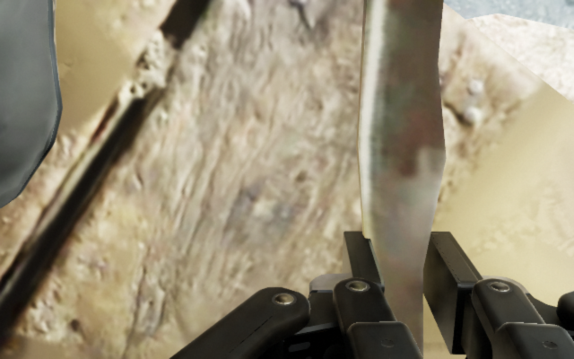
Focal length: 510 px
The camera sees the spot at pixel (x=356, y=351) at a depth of 95 mm.
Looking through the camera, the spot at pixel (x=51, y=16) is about 141 mm away.
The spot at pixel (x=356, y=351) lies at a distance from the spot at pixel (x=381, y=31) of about 90 mm.
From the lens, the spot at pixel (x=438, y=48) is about 144 mm away.
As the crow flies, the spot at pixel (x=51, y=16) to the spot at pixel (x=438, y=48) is 109 mm.
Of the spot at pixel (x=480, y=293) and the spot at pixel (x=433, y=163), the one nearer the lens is the spot at pixel (x=480, y=293).
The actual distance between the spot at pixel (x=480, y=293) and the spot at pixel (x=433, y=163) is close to 45 mm.
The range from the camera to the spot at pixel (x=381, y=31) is 143 mm.
